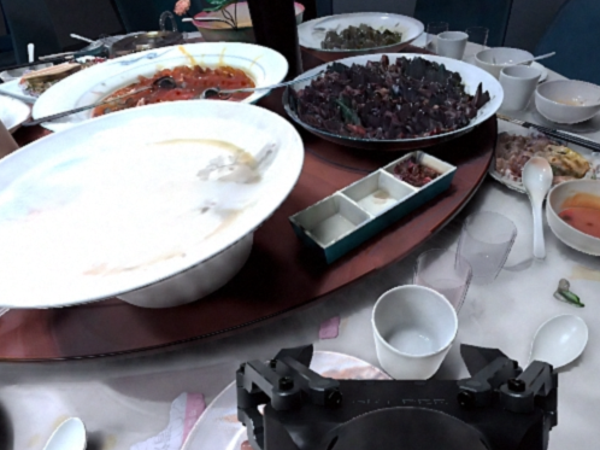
end effector tip to the white ceramic spoon at (552, 343) distance: 20.8 cm
end effector tip to the small glass at (475, 240) distance: 17.9 cm
end effector tip to the white cup at (415, 346) distance: 12.1 cm
end effector tip to the divided condiment tray at (381, 192) distance: 25.6 cm
end effector tip to the big white bowl at (94, 218) distance: 28.1 cm
end effector tip to the surface at (123, 170) distance: 33.1 cm
end effector centering move for the surface at (242, 349): 14.2 cm to the left, 4.1 cm down
L/R of the surface at (518, 339) w.r.t. gripper: right
